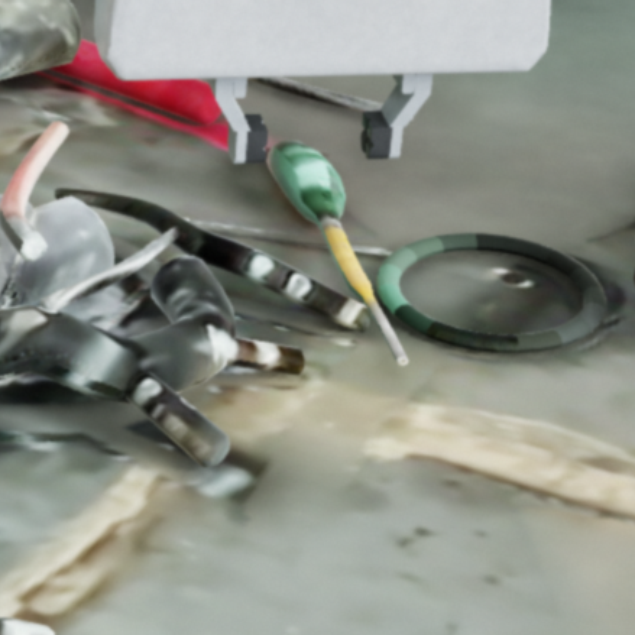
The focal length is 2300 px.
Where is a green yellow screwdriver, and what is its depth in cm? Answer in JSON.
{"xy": [321, 206], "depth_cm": 102.7}
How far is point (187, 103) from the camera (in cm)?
112.2
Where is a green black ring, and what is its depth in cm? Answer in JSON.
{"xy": [399, 261], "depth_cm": 100.9}
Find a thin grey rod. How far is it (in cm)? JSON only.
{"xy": [294, 88], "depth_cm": 116.4}
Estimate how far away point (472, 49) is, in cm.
102.2
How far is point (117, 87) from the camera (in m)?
1.14
